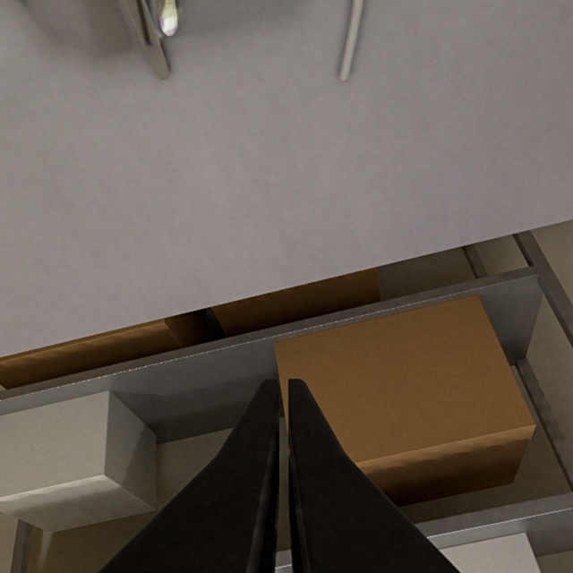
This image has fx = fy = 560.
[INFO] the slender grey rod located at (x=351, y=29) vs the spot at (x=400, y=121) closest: slender grey rod located at (x=351, y=29)
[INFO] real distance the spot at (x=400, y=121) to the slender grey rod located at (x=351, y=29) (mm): 112
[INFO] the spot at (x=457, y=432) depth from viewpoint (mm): 1019
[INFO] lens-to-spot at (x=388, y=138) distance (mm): 539
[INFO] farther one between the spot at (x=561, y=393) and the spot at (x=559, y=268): spot at (x=559, y=268)
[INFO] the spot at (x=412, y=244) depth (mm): 670
